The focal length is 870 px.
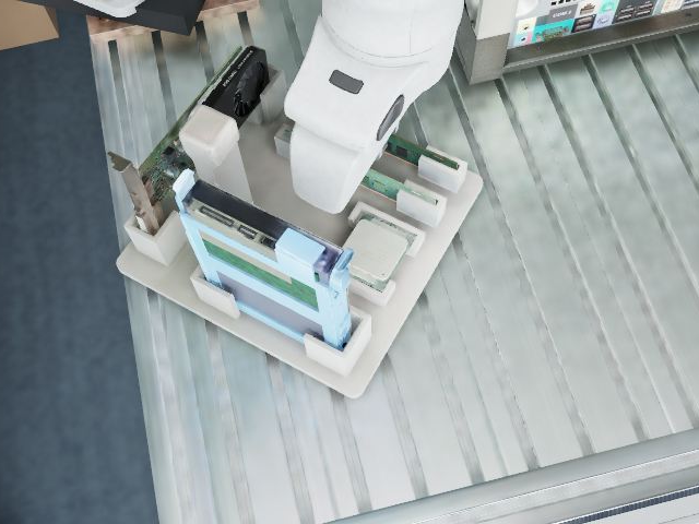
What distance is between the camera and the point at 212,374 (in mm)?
640

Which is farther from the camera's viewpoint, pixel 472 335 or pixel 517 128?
pixel 517 128

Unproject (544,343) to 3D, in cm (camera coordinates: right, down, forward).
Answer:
(14.6, 6.1, 65.5)

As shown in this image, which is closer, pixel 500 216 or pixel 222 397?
pixel 222 397

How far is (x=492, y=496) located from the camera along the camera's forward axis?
595 millimetres

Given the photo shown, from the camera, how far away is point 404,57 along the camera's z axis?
1.752 ft

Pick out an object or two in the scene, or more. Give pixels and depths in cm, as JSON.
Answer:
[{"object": "hard drive", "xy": [233, 258], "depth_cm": 55.8}, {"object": "green ram stick", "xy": [371, 176], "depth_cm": 67.5}, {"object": "silver cpu", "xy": [390, 241], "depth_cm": 65.7}]

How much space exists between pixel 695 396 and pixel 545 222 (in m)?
0.170

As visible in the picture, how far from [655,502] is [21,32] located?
1643 mm

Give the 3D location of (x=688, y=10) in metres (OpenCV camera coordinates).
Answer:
(0.290, -0.215, 0.747)

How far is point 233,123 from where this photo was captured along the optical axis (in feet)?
1.836

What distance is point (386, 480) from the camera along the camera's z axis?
60.2cm

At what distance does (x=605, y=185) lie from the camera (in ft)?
2.293

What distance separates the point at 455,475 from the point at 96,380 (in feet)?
3.453

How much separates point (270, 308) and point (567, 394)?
0.741 feet

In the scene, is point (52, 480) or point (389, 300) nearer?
point (389, 300)

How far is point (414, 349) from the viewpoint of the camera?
0.643 m

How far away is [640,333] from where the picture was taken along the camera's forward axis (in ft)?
2.110
